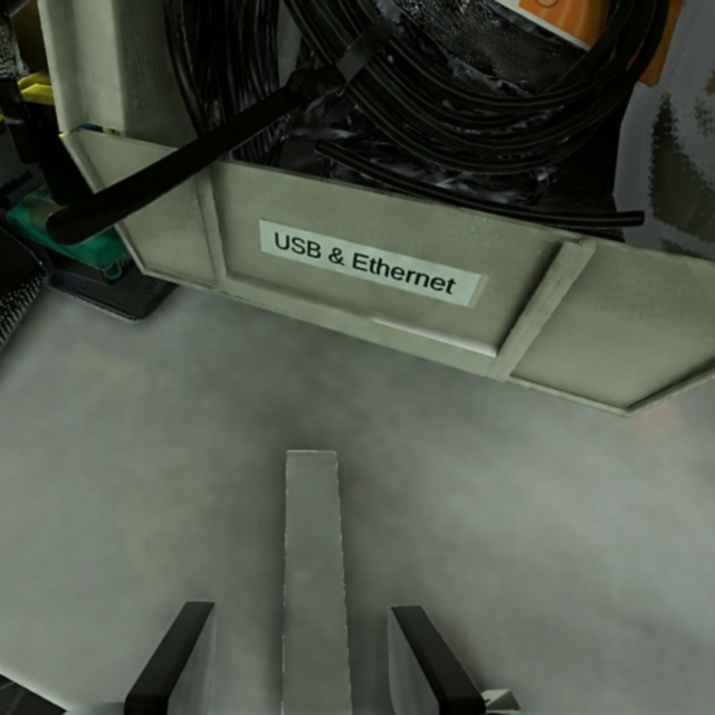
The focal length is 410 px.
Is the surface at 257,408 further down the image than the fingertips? No.
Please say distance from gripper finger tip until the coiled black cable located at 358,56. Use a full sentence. Measured from the fingertips, the coiled black cable located at 358,56 is 17.1 centimetres away.
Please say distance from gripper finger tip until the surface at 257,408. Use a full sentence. Measured from the fingertips, the surface at 257,408 is 8.9 centimetres away.
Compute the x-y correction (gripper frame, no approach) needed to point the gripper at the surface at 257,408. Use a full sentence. Aligning the claw with the surface at 257,408 in the gripper's frame takes 1.9 centimetres left and 5.5 centimetres up.
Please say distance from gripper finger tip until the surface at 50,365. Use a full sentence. Measured from the fingertips, the surface at 50,365 is 15.7 centimetres away.
